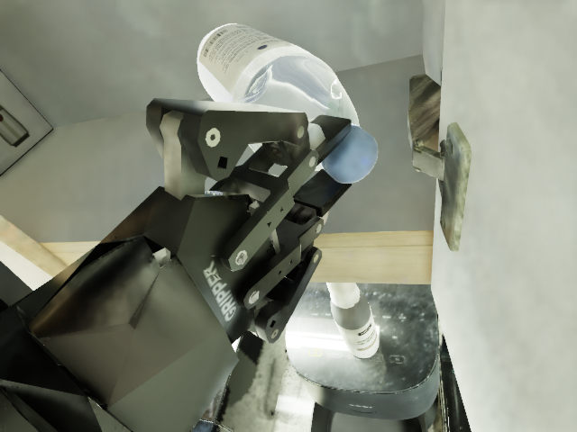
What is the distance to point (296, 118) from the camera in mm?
131

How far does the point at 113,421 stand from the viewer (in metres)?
0.08

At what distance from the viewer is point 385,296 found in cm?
57.4

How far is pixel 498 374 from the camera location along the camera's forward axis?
0.13 m

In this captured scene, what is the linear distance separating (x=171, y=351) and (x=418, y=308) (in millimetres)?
525

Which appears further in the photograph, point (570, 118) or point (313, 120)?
point (313, 120)

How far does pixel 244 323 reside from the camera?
6.17 inches

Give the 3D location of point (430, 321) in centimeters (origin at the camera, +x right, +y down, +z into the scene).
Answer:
(22.7, 16.9, 52.4)

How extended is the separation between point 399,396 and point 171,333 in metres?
0.50

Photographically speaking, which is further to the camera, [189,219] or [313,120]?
[313,120]

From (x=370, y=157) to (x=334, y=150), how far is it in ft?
0.07

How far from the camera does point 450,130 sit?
129 millimetres

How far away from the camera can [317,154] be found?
0.15m

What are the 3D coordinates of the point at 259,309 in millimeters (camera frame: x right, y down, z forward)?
(-15, 49, 173)

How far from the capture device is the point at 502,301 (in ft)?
0.36

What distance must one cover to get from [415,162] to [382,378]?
42.8cm

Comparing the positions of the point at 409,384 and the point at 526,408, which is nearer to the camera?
the point at 526,408
